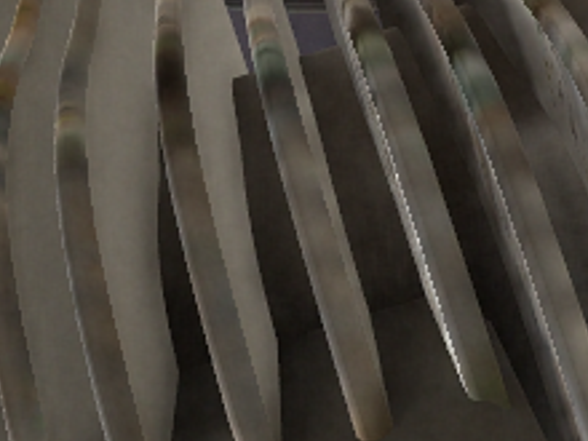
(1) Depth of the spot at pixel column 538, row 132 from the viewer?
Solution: around 131 millimeters
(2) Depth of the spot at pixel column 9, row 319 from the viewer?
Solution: around 103 millimeters
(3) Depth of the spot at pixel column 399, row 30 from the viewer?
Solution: around 167 millimeters
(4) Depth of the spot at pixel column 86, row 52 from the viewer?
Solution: around 132 millimeters
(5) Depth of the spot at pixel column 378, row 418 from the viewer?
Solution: around 100 millimeters
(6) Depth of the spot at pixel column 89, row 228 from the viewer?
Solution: around 108 millimeters
